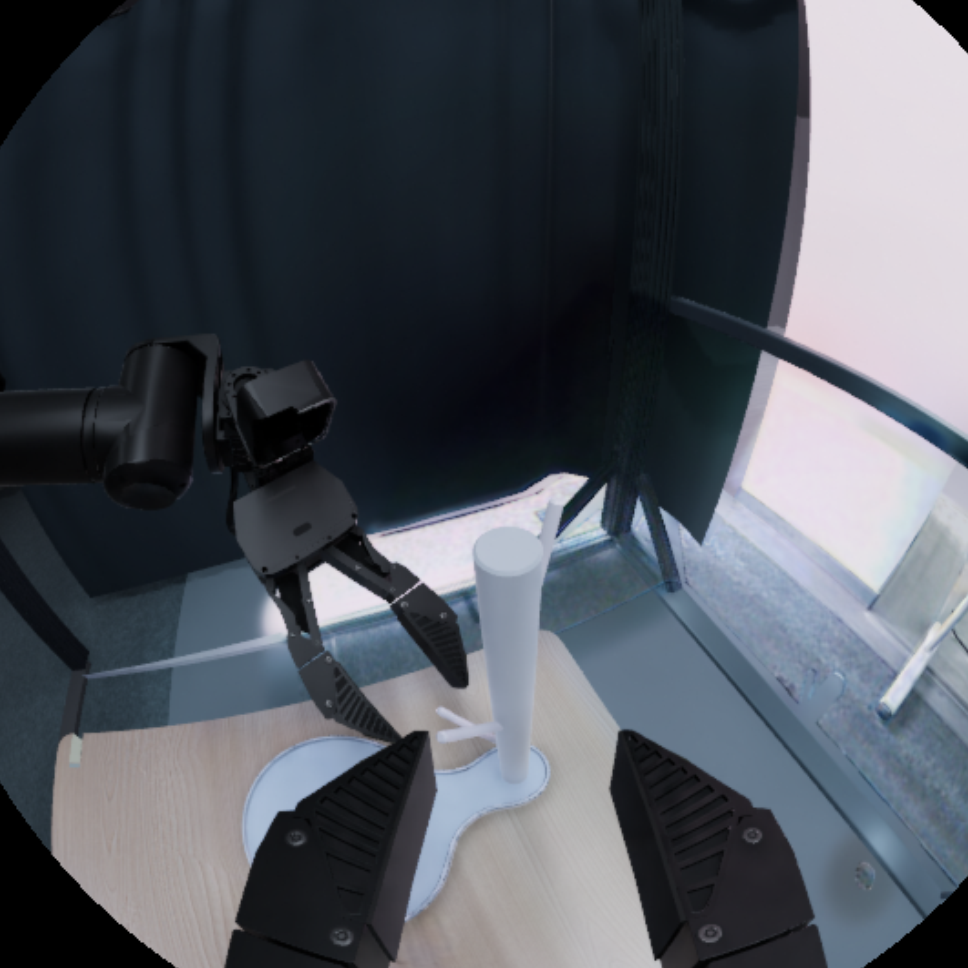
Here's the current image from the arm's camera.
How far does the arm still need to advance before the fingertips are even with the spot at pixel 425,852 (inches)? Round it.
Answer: 3 in
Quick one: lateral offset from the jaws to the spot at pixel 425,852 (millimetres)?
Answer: 67 mm to the left
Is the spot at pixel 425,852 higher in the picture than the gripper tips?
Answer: no
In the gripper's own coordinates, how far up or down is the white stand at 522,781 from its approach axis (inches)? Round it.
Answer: 6 in down
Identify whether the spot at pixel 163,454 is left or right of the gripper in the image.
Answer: left
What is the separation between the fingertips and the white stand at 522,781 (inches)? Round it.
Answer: 8 in
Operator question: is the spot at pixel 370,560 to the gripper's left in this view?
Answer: yes
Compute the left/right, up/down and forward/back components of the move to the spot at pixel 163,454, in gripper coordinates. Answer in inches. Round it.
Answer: 10 in to the left; 4 in up; 4 in forward
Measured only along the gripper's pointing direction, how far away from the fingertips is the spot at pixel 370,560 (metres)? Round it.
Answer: 0.16 m
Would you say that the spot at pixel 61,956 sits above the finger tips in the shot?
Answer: no
